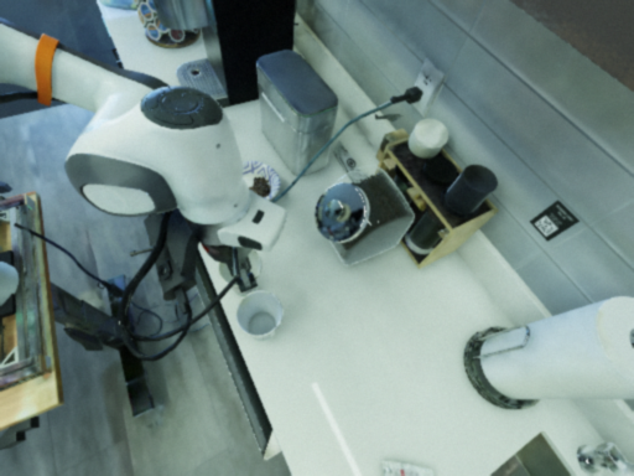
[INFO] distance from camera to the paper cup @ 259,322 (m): 0.69
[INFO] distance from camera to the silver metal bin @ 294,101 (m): 0.74
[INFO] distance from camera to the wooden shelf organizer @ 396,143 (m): 0.74
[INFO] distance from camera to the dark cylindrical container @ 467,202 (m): 0.63
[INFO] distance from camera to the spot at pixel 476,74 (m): 0.62
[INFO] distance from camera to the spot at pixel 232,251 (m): 0.42
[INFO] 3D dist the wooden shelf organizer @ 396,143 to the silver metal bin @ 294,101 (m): 0.26
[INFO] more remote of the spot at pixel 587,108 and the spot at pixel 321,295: spot at pixel 321,295
